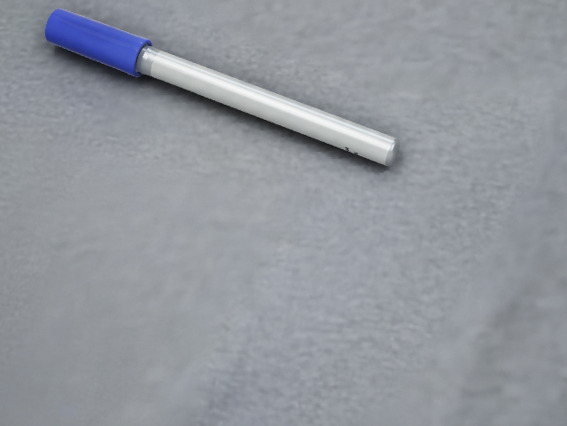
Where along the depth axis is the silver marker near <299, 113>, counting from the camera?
about 49.2 cm

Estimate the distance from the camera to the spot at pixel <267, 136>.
about 50.4 cm

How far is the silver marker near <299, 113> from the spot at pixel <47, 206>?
about 11.3 cm

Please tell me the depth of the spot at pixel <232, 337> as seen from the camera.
about 46.8 cm

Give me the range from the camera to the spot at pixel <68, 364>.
about 47.0 cm

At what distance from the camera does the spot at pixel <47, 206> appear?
about 50.0 cm

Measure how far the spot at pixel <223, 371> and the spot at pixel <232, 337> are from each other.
about 1.4 cm

